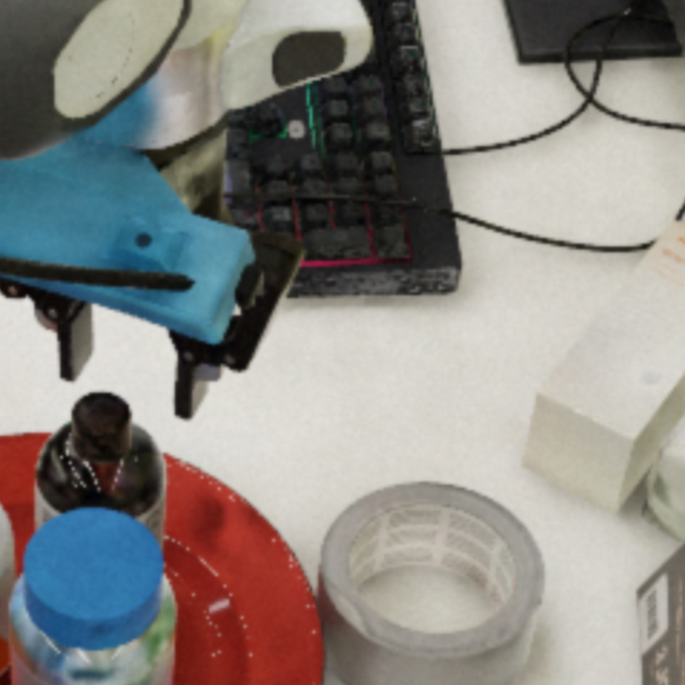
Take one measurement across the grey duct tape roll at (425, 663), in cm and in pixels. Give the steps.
Real size ≈ 10.0 cm
Edges: (318, 580), (535, 616)
Apparent size = √((535 - 318)² + (616 - 580)²) = 220 px
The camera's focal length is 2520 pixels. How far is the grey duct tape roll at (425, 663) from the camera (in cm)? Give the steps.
Depth = focal length × real size / apparent size = 2520 × 10.0 / 220 = 114.5 cm
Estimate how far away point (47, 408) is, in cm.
129.4
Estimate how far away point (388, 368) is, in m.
1.307
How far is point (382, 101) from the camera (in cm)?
138.7
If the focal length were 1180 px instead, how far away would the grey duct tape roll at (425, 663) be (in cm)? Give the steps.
Depth = focal length × real size / apparent size = 1180 × 10.0 / 220 = 53.6 cm
